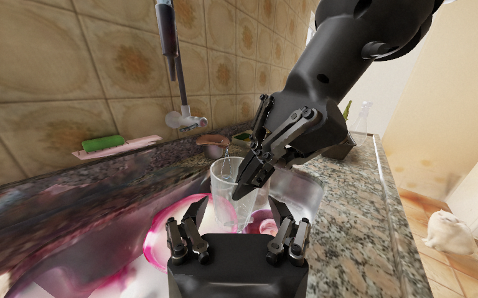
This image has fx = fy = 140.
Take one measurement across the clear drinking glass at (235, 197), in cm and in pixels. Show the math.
Real size ~ 10.4 cm
Edge pixels: (231, 156), (239, 230)
Apparent size = sqrt((239 - 231)**2 + (230 - 156)**2) = 74 px
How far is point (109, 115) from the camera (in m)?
0.328
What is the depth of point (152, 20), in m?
0.342
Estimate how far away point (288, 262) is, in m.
0.092
